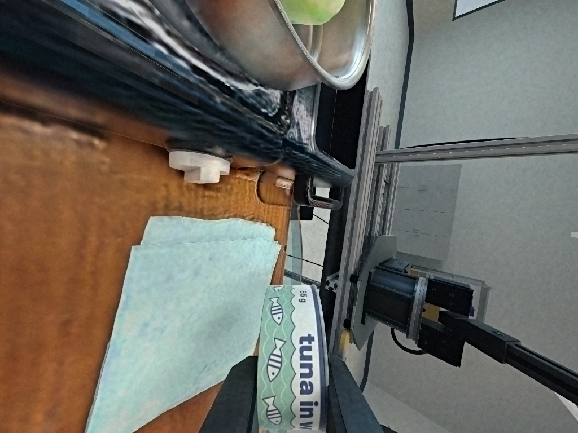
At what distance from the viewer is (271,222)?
169mm

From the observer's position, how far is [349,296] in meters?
0.282

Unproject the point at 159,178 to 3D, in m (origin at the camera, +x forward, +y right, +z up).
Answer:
(0.096, -0.067, 0.020)

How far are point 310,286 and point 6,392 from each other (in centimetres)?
12.5

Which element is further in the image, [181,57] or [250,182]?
[250,182]

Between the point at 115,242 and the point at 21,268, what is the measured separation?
0.083ft

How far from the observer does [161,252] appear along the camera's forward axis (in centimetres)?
9.6

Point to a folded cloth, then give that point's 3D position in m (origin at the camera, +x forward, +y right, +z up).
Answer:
(192, 330), at (0.115, -0.061, -0.071)

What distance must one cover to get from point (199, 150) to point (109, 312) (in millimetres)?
86

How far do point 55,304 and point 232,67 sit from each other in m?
0.118

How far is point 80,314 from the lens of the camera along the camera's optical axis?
0.258 ft

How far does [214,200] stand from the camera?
0.121 m

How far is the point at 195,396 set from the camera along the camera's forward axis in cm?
12.7

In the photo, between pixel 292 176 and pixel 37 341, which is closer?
pixel 37 341

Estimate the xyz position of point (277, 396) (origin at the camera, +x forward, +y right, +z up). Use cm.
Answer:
(7.4, -0.5, -7.3)

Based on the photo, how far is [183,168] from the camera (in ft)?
0.304

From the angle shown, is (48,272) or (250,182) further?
(250,182)

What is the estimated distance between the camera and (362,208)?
0.280m

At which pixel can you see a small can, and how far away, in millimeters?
(300, 389), 74 millimeters
